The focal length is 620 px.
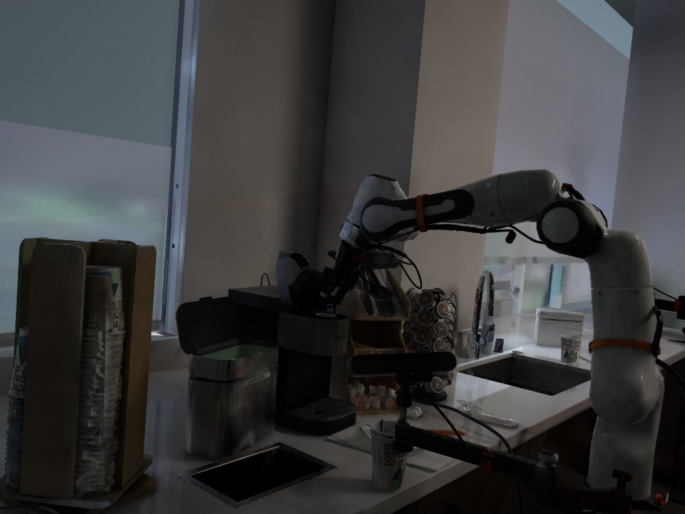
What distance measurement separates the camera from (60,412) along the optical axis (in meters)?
1.045

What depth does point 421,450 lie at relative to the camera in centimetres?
149.5

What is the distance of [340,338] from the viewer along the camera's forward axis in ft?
5.064

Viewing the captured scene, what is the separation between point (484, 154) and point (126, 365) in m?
1.941

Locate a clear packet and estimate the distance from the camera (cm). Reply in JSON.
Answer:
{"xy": [476, 409], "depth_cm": 180.0}

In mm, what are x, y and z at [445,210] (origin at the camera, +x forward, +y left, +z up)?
(1299, -214, 97)

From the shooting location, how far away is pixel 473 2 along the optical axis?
2456 mm

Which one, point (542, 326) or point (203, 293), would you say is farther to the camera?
point (542, 326)

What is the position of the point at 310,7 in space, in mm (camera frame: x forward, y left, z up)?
(2385, 121, 954)

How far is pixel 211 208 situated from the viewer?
6.995 ft

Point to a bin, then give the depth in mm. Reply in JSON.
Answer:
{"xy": [243, 376], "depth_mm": 1382}

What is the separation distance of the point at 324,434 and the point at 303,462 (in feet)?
0.483

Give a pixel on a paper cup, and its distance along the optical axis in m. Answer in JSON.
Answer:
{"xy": [375, 426], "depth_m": 1.309}

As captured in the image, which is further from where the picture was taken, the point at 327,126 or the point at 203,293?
the point at 327,126

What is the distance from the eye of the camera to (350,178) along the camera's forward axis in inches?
96.00

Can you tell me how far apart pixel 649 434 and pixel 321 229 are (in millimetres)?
1576

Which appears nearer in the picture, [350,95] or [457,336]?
[350,95]

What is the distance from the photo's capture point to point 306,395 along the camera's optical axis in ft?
5.436

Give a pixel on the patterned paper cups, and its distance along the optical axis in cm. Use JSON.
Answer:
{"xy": [389, 463], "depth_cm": 125.1}

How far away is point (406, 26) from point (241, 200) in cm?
86.8

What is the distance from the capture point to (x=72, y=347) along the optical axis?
1.037 m

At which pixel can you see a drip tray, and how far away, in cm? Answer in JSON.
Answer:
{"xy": [329, 428], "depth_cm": 155.3}
